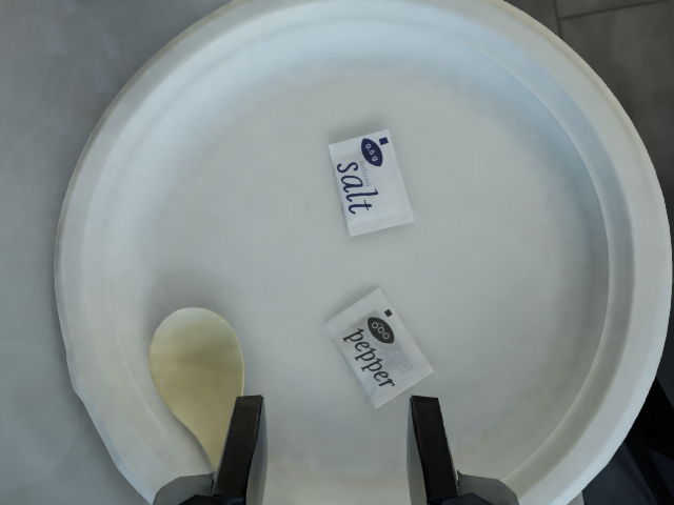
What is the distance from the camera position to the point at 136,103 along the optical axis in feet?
0.95

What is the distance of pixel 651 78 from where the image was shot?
1147 mm

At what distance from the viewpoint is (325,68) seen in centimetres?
30.4

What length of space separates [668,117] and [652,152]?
59 millimetres

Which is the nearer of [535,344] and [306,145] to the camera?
[535,344]

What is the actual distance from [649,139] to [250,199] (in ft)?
3.24

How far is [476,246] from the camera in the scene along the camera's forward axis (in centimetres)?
28.9

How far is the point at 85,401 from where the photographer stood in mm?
280

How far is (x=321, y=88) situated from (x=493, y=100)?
6.9cm

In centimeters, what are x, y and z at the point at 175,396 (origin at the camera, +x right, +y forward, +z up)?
(-6.2, 28.7, -5.5)

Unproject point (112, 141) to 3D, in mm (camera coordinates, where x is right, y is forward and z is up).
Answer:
(-87, 290, 43)

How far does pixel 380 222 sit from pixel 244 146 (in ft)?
0.21

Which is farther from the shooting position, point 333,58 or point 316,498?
point 333,58

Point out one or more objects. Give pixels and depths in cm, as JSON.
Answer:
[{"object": "pepper packet", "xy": [380, 355], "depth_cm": 28.5}, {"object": "spoon", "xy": [193, 345], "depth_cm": 29.5}, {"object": "salt packet", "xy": [362, 174], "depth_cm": 29.5}]

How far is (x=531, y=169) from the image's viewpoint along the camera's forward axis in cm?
28.9

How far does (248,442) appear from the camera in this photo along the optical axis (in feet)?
0.53

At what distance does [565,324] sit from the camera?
280 mm
